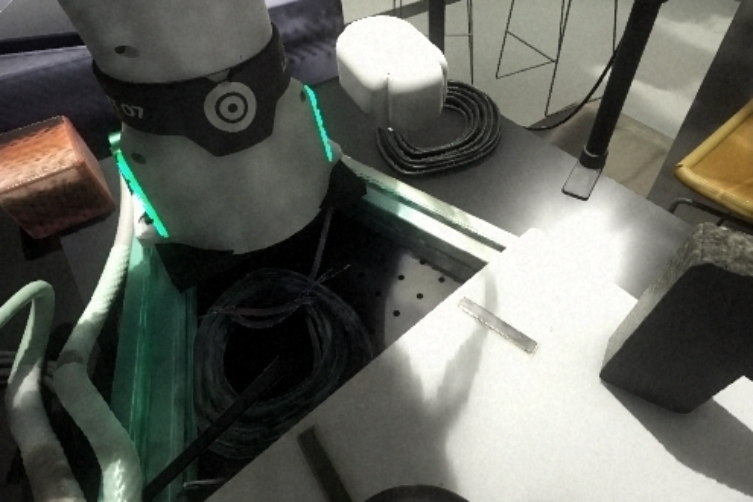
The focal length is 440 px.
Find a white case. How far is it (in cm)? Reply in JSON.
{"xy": [384, 84], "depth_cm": 47.0}
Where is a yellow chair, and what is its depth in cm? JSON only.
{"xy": [727, 172], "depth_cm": 78.5}
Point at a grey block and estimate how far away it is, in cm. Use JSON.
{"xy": [708, 332], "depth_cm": 20.5}
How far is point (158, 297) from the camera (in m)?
0.329
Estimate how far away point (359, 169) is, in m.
0.425
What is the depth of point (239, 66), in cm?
26.7
